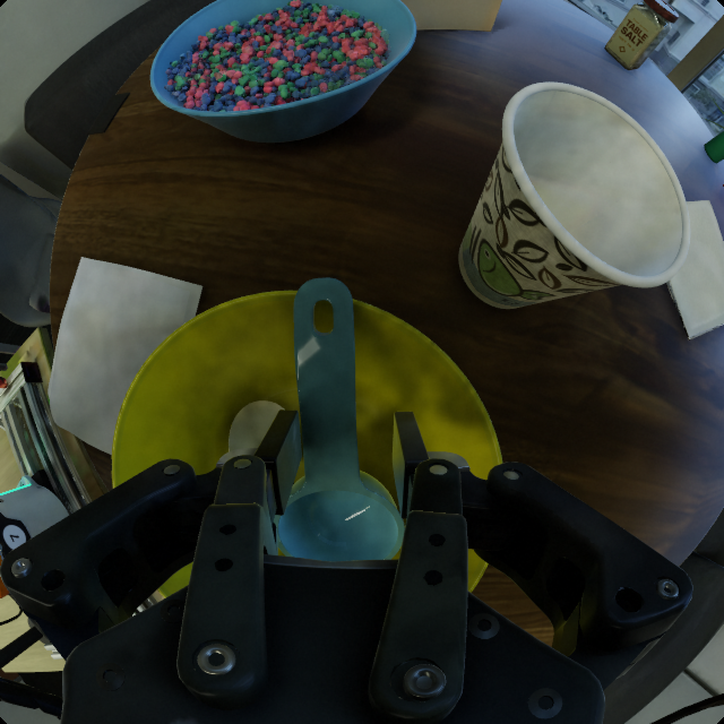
Measured from the camera, the blue bowl near (347, 104) is 163 millimeters away.
Measured from the camera, the cup near (572, 203) is 153 millimeters away.
Measured from the camera, point (646, 414) is 198 millimeters away.
Measured from the camera, point (513, 322) is 200 millimeters away.
